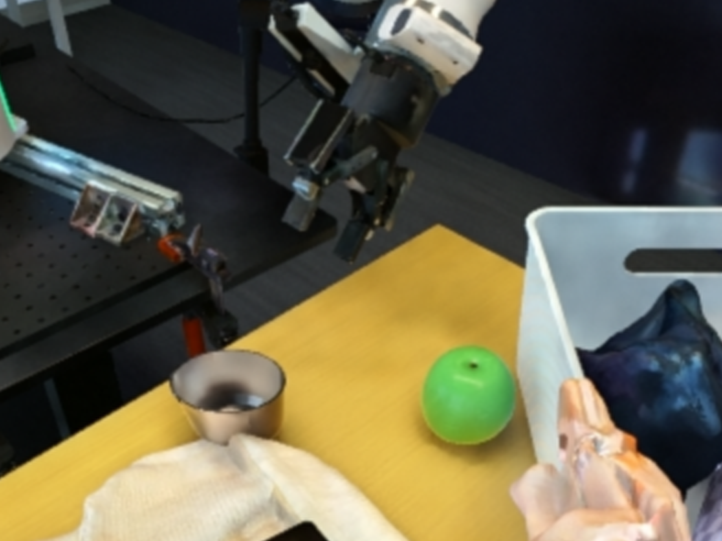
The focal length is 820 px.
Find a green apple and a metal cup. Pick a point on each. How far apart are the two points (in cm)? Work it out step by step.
Green apple: at (454, 388), depth ≈ 64.7 cm
Metal cup: at (252, 394), depth ≈ 71.1 cm
Offset in the image plane ≈ 16.9 cm
Depth offset = 71.1 - 64.7 = 6.4 cm
Total distance = √(offset in the image plane² + depth offset²) = √(16.9² + 6.4²) = 18.1 cm
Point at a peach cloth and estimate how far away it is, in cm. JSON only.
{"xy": [586, 537], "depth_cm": 41.3}
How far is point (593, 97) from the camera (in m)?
2.22
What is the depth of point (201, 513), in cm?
60.4
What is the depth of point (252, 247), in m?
0.91
